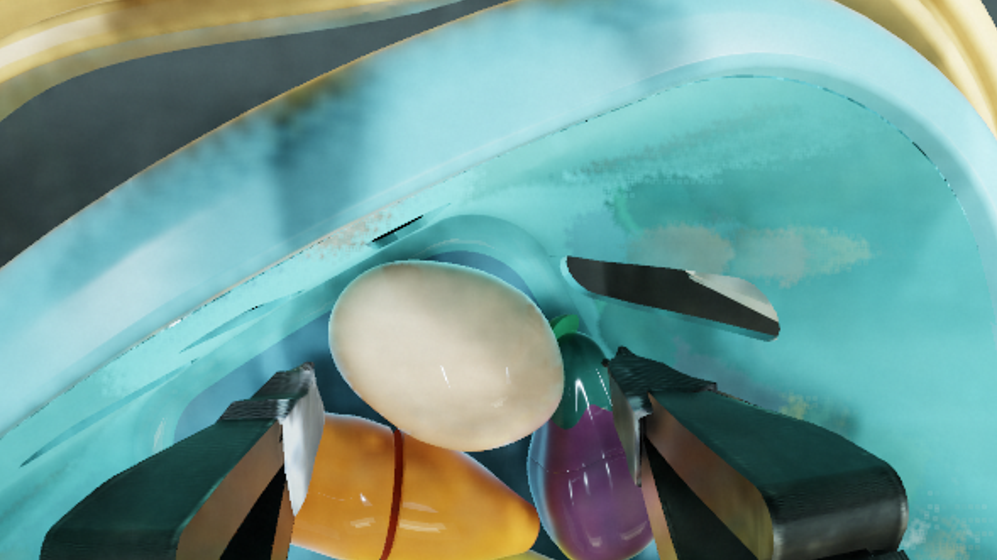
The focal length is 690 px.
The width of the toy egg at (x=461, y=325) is 53 millimeters.
